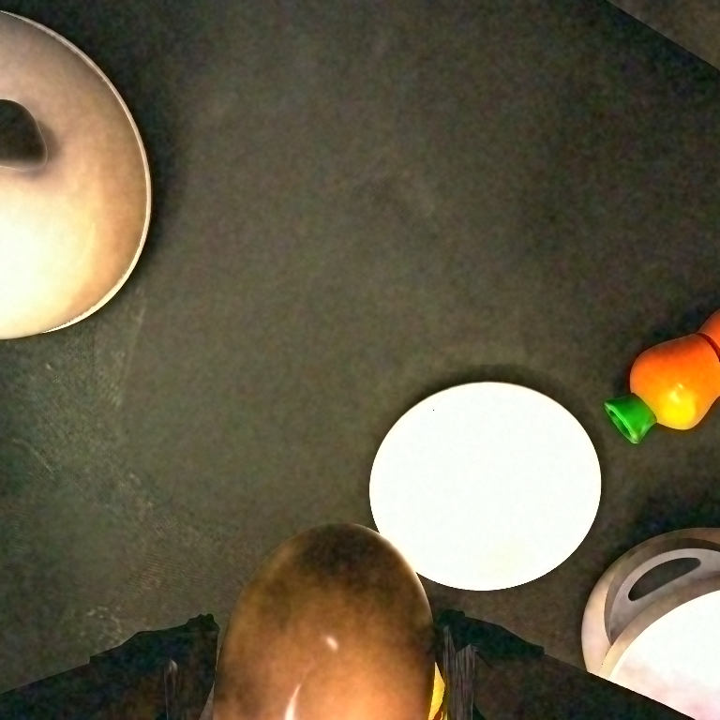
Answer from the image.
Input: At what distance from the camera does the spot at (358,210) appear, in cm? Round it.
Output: Maybe 27 centimetres.
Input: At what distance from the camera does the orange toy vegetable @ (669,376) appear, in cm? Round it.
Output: Maybe 25 centimetres.
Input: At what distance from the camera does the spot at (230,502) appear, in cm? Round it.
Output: Maybe 31 centimetres.
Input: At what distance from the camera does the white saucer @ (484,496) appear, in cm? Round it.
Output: Maybe 30 centimetres.
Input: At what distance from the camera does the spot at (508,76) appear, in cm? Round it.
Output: Maybe 25 centimetres.
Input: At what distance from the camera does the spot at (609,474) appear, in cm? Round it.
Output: Maybe 30 centimetres.
